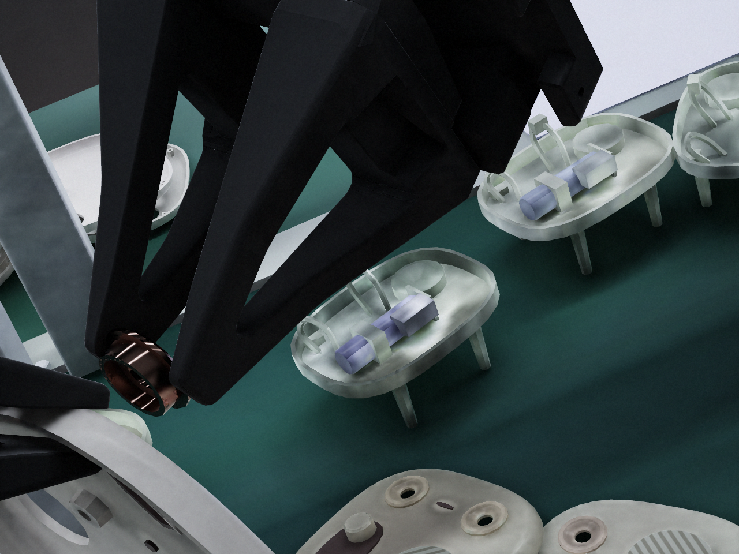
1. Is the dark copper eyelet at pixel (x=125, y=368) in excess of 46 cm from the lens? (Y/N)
N
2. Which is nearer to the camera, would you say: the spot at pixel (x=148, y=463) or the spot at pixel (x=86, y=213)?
the spot at pixel (x=148, y=463)
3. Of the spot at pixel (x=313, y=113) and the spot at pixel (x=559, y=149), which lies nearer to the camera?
the spot at pixel (x=313, y=113)
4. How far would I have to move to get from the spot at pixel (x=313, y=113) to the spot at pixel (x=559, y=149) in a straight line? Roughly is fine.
around 59 cm
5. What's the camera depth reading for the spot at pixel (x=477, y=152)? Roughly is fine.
around 34 cm
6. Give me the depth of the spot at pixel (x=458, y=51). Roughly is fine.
around 34 cm
